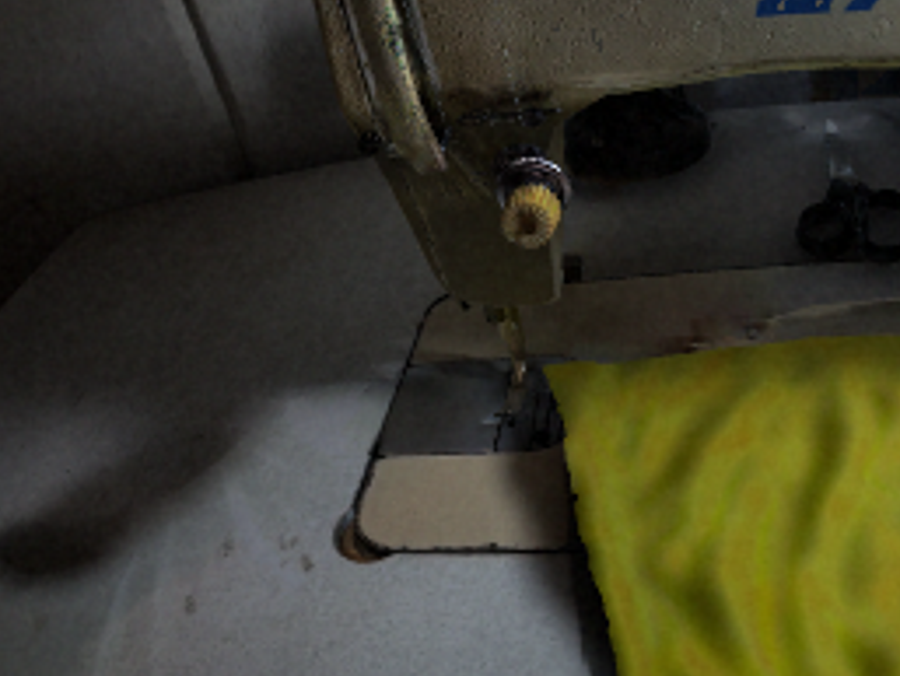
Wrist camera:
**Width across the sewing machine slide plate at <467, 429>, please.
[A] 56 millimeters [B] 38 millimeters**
A

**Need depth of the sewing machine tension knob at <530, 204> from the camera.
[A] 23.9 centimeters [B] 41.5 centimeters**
A

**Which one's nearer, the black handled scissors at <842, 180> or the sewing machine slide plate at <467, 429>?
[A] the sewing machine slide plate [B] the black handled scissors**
A

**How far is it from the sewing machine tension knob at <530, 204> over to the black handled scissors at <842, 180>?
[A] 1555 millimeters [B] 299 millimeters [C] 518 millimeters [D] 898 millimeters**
B

